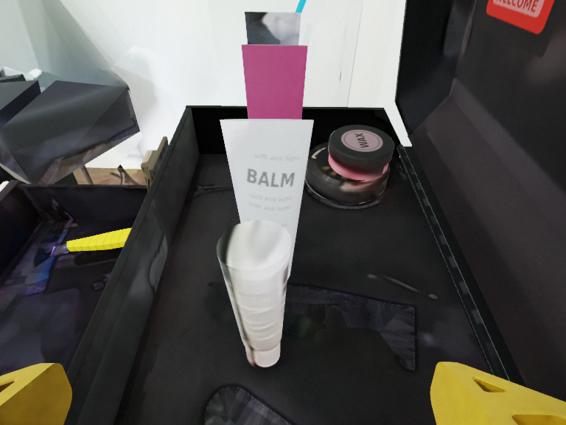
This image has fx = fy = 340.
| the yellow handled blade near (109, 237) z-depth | 0.378 m |
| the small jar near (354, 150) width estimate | 0.059 m |
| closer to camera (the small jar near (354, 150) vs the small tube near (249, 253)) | the small tube |
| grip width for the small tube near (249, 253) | 0.029 m |
